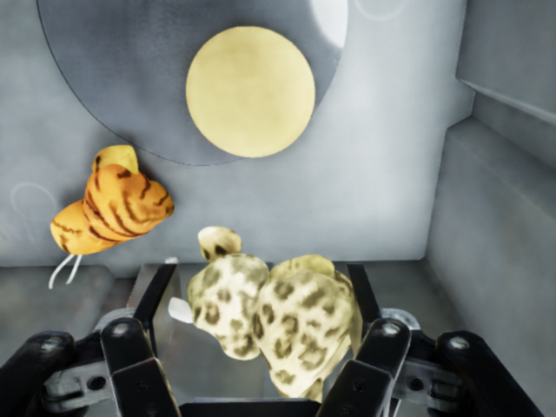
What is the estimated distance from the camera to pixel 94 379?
0.126 metres

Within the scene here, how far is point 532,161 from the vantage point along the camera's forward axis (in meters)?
0.185

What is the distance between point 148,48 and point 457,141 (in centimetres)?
17.6

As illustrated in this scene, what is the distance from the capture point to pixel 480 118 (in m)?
0.230

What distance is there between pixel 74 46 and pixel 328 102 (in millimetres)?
141

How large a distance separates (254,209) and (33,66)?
150 mm

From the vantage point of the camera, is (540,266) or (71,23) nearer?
(540,266)

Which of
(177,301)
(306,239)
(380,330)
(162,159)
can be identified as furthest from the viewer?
(306,239)

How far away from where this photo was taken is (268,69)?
0.225 meters

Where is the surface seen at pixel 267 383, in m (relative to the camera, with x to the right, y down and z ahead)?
(-0.006, 0.090, 0.214)

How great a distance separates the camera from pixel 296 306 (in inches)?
5.69

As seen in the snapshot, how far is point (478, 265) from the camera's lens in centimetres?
21.7

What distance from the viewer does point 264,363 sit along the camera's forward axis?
221 mm

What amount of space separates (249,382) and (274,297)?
8.6 centimetres

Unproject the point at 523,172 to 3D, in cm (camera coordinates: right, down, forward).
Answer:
(10.8, -1.6, 18.4)

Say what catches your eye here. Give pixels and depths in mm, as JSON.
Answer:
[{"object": "plush tiger", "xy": [108, 223], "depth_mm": 233}, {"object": "yellow disc", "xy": [238, 68], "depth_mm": 225}, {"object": "plush leopard", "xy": [294, 309], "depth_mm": 144}]

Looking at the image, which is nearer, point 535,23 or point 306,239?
point 535,23

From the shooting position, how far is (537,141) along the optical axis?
18.4 centimetres
